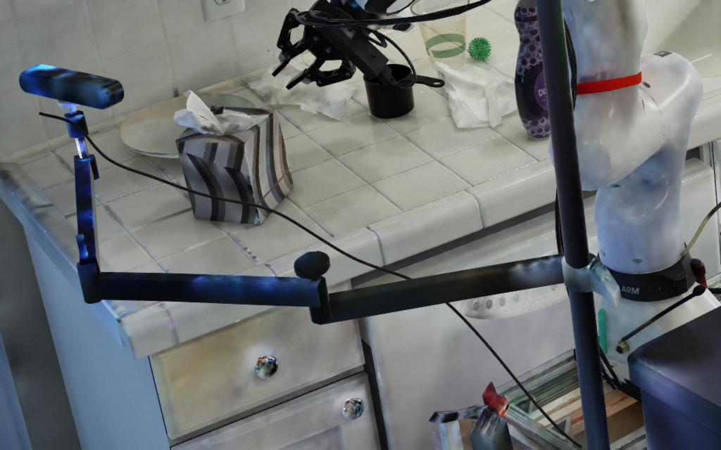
How much distance separates the camera from the white paper towel near (465, 94)? Reply in plain English. Answer: From the lens, the white paper towel near (465, 94) is about 10.6 ft away.
what depth is the tissue near (200, 107) at
Reply in plain English. Answer: The range from the camera to the tissue near (200, 107) is 9.7 ft.
Give the depth of the surface at (345, 17) relative to the camera. Reply in plain English. Answer: Measured from the camera, the surface at (345, 17) is 9.7 ft away.
